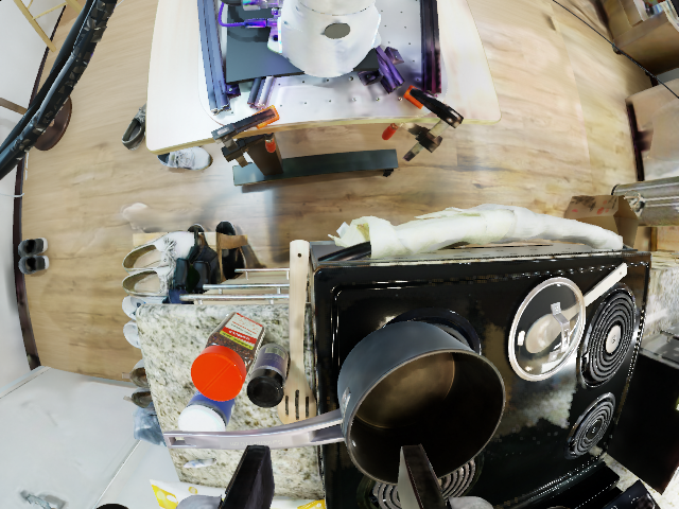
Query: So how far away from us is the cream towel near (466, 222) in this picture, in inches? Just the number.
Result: 17.7
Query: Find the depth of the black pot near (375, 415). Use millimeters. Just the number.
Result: 372
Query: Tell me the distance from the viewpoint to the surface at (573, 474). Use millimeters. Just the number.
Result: 468
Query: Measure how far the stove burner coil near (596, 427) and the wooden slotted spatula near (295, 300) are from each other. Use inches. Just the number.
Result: 29.3
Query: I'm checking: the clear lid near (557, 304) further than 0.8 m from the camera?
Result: No
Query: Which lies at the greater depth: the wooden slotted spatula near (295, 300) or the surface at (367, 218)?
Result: surface at (367, 218)
